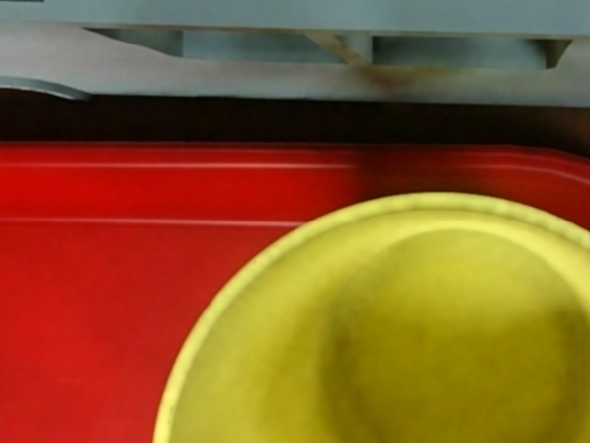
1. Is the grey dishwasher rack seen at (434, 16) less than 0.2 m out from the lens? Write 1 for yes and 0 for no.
1
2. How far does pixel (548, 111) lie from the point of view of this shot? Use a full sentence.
The estimated depth of pixel (548, 111) from the camera is 0.224 m.
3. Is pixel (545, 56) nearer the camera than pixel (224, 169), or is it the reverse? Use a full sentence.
Out of pixel (545, 56) and pixel (224, 169), closest to the camera is pixel (545, 56).
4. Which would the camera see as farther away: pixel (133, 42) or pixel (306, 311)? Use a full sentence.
Between pixel (133, 42) and pixel (306, 311), the more distant from the lens is pixel (306, 311).
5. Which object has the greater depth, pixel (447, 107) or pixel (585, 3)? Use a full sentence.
Out of pixel (447, 107) and pixel (585, 3), the one further from the camera is pixel (447, 107).
